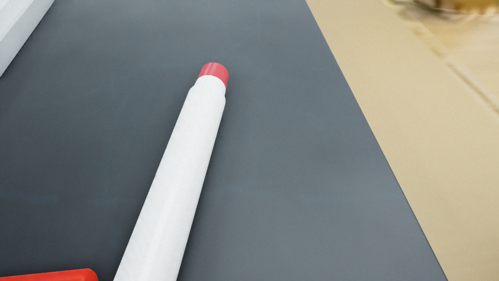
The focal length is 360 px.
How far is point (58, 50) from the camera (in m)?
0.20
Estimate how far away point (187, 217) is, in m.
0.11
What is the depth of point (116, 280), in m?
0.09
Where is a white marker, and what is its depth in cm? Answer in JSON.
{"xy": [152, 262], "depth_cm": 9.4}
